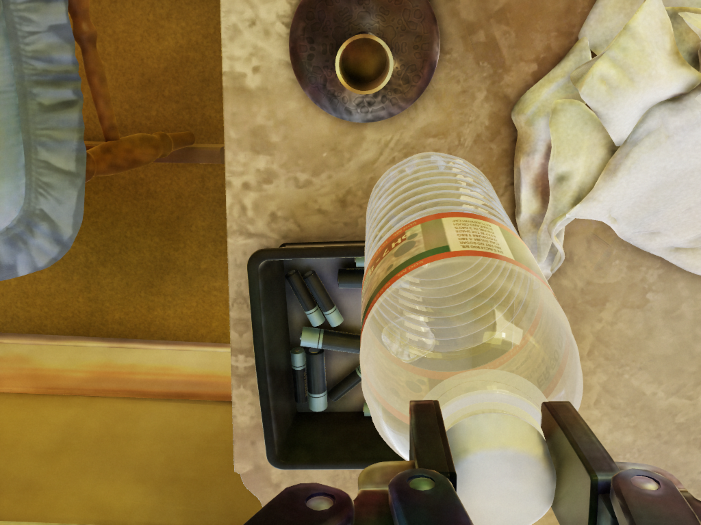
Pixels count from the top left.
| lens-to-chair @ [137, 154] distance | 31in |
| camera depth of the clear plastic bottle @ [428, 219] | 9in |
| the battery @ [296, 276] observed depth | 19in |
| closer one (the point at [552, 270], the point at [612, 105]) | The point at [612, 105] |
